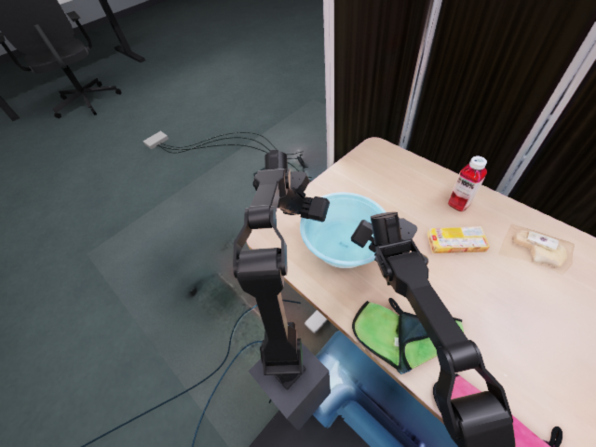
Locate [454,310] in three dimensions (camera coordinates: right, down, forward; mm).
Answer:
(406, 225, 803)

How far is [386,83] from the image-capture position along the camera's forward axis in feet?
4.19

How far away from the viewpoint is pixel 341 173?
3.792 ft

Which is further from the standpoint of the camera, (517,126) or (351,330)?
(517,126)

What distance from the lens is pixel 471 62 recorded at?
1181 millimetres

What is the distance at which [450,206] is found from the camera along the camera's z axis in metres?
1.01

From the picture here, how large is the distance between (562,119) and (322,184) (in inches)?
34.70

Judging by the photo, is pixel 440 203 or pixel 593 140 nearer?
pixel 440 203

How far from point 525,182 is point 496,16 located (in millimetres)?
677

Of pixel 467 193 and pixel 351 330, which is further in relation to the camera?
pixel 467 193

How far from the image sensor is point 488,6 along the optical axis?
1043 millimetres

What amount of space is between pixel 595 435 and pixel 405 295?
49.8 centimetres

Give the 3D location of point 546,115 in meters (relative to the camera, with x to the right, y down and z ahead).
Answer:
(0.893, -0.387, 1.118)

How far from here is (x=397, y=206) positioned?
103.4 cm

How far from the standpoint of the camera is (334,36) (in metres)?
1.00

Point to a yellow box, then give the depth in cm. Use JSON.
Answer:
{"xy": [453, 239], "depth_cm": 90.0}

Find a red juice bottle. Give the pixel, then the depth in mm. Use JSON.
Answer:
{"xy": [458, 201], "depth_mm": 969}

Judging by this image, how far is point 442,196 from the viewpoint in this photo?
3.421 feet

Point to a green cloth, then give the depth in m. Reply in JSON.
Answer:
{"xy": [416, 347], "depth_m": 0.730}

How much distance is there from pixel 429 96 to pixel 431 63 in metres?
0.14
